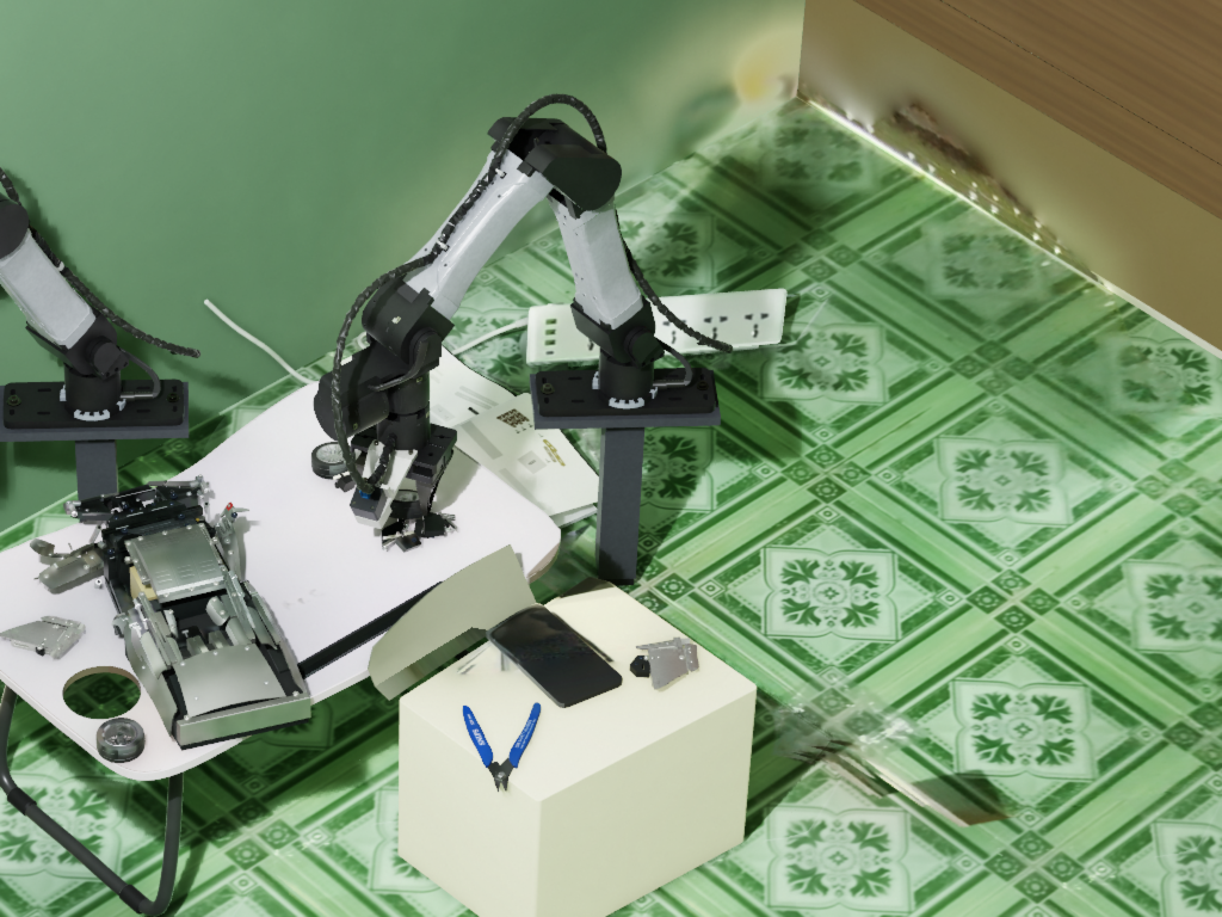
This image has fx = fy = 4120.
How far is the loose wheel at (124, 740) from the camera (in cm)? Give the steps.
Real size ~ 4.8 cm
Opposite edges: (96, 740), (144, 740)
Size in pixels = 144 - 96 = 48 px
Distance from the camera = focal length * real size / size in pixels = 4120 * 4.8 / 48 = 412.0 cm
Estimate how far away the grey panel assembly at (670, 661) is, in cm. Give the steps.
Real size ~ 7.5 cm
Opposite edges: (631, 671), (697, 656)
Size in pixels = sqrt((697 - 631)**2 + (671 - 656)**2) = 68 px
Distance from the camera = focal length * real size / size in pixels = 4120 * 7.5 / 68 = 454.4 cm
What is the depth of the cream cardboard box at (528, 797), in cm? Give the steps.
Real size ~ 40.7 cm
Opposite edges: (417, 869), (730, 667)
Size in pixels = sqrt((730 - 417)**2 + (869 - 667)**2) = 373 px
Distance from the camera = focal length * real size / size in pixels = 4120 * 40.7 / 373 = 449.6 cm
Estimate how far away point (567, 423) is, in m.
4.625
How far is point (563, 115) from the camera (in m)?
5.228
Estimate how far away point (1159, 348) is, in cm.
520.1
